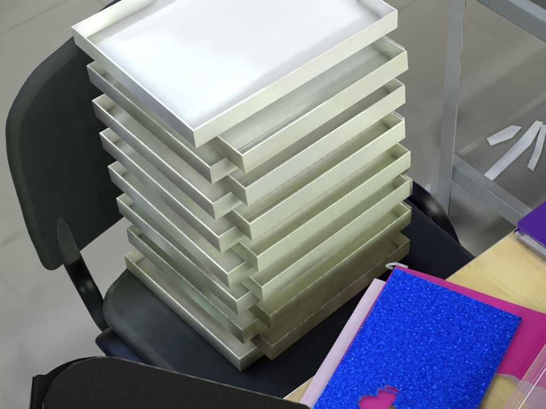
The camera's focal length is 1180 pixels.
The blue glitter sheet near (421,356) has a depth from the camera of 1.25 meters.
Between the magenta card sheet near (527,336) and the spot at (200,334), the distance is 0.51 meters.
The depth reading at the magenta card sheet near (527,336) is 1.26 meters.
